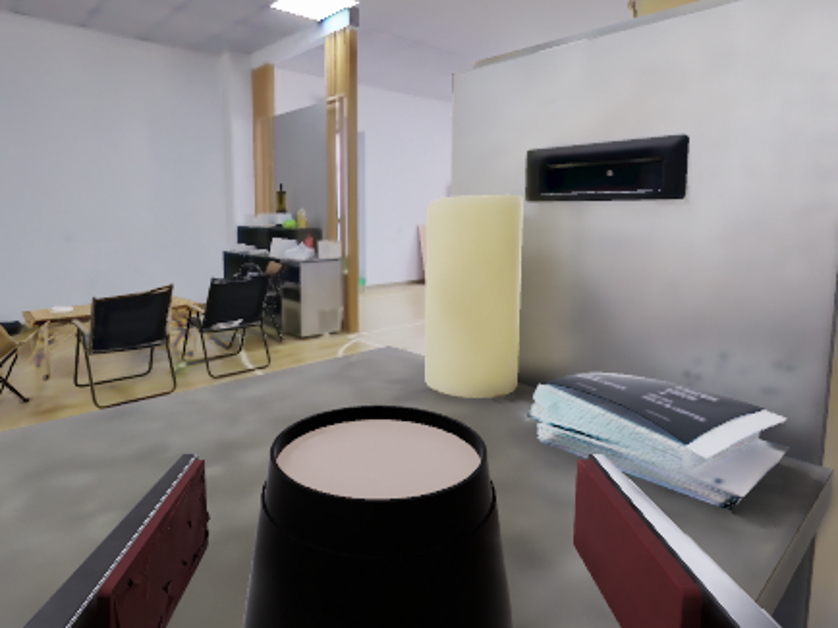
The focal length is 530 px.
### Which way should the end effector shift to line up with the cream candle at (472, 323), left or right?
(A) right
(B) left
A

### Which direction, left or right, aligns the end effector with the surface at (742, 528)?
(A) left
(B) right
B

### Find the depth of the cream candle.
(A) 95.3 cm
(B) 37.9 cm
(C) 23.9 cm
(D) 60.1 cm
B

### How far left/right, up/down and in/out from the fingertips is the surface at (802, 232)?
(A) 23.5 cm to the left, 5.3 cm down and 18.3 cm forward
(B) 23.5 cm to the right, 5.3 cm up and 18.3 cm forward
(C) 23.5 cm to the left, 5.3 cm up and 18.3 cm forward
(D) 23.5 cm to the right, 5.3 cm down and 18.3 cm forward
B

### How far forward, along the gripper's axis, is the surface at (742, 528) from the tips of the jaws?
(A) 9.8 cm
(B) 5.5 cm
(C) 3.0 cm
A

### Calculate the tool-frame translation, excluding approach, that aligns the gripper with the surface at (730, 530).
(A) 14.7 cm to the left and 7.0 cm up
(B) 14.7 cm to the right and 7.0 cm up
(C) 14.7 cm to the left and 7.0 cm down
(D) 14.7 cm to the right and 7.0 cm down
D

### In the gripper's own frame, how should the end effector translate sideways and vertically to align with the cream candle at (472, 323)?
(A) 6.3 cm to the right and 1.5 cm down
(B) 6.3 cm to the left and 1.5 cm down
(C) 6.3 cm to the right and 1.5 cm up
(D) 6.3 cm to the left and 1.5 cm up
A

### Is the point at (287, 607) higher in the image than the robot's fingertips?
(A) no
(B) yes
A

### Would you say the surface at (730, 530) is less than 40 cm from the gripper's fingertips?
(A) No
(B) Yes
B

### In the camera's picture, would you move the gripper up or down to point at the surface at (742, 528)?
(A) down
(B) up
A

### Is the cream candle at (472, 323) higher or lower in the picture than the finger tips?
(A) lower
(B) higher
B

